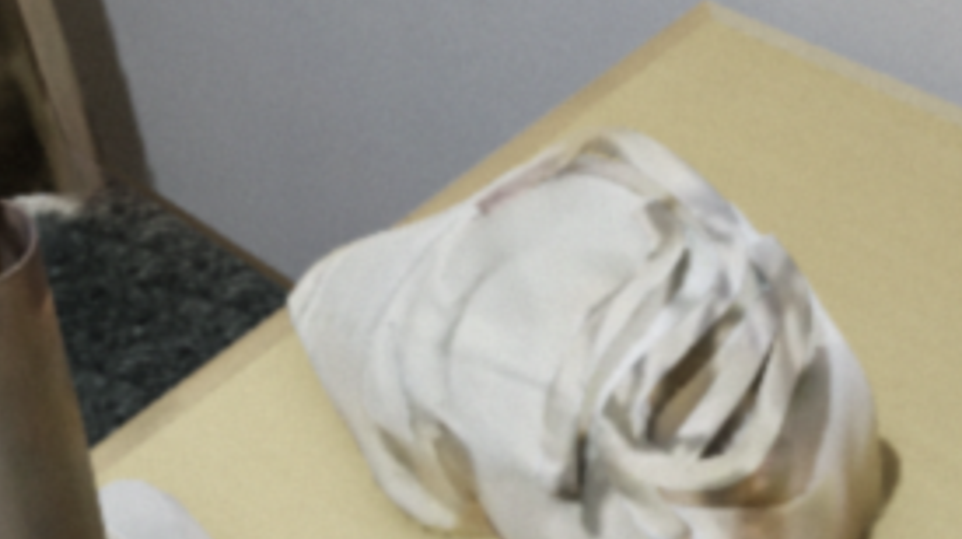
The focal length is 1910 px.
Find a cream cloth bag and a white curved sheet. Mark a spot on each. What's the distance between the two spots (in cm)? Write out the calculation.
Cream cloth bag: pixel (687, 449), depth ≈ 78.4 cm
White curved sheet: pixel (148, 530), depth ≈ 83.8 cm
Difference across the image ≈ 22.7 cm
Depth difference = 83.8 - 78.4 = 5.4 cm
Distance = √(difference across the image² + depth difference²) = √(22.7² + 5.4²) = 23.3 cm
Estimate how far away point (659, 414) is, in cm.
79.4
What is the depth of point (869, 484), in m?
0.859
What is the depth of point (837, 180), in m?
1.042
